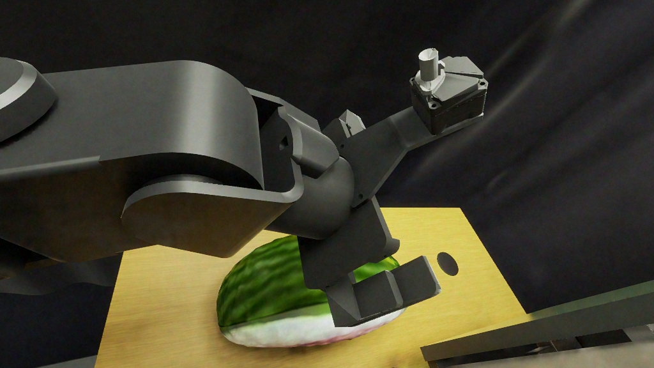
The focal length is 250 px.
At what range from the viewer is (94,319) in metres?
0.863

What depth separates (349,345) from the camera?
414 millimetres

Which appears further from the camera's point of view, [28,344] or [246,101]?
[28,344]

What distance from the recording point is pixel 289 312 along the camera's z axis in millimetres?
291

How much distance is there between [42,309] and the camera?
832 mm

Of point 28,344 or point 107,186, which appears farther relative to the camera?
point 28,344

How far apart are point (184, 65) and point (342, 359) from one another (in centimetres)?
44.9

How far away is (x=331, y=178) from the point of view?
133mm

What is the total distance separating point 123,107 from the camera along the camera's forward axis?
8.8cm

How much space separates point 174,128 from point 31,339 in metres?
1.234

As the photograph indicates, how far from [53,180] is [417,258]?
152 millimetres

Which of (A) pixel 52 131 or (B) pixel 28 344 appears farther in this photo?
(B) pixel 28 344

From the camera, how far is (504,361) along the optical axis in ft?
0.772

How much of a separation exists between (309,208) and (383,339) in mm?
423

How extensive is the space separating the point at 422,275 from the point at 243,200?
0.102 m

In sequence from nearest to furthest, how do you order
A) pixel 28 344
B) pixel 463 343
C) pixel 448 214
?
pixel 463 343
pixel 448 214
pixel 28 344

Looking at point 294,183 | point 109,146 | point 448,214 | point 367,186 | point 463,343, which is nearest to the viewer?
point 109,146

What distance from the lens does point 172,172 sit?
0.083 m

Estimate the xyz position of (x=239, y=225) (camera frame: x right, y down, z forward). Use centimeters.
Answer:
(-3.6, 1.7, 10.1)

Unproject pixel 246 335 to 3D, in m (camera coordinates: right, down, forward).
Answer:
(-0.097, 0.183, 0.300)

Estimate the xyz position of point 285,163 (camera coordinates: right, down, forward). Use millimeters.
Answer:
(-19, -9, 115)

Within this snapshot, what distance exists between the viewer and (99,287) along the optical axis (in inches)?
36.21
